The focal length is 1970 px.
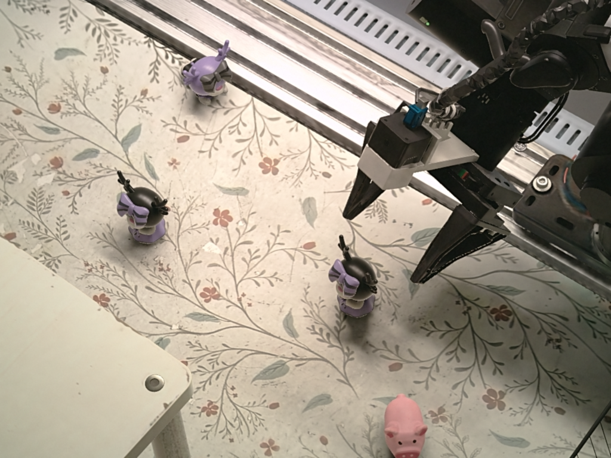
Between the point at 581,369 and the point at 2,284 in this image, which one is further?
the point at 581,369

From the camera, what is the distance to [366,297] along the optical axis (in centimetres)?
154.0

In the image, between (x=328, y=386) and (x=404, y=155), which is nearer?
(x=404, y=155)

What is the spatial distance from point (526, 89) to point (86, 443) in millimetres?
477

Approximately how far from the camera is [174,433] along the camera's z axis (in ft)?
3.915

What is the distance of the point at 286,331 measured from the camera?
156.9cm

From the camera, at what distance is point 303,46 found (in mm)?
1723

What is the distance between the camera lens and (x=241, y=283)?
1.596m

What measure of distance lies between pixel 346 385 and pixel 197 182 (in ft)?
0.755

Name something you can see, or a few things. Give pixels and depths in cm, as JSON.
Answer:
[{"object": "purple plastic toy", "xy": [207, 82], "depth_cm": 165.7}, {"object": "pink plastic toy", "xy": [412, 427], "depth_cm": 148.8}, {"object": "black wire basket", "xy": [593, 427], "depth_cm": 114.0}]

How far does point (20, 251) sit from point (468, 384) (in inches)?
18.00

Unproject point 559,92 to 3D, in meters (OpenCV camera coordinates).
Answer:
(0.180, -0.097, 1.394)

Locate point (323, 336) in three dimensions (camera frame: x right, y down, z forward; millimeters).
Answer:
(14, 86, 1565)

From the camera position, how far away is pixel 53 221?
1.637m

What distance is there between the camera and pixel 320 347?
1.560 meters

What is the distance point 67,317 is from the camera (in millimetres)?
1185

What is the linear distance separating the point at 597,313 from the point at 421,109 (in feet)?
0.908

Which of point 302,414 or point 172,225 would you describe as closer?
point 302,414
